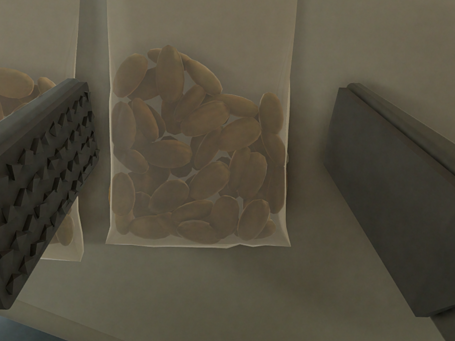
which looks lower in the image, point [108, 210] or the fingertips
point [108, 210]
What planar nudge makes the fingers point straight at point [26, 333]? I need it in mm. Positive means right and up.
[-208, -329]
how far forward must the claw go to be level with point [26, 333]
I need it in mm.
139
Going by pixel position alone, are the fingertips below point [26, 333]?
no
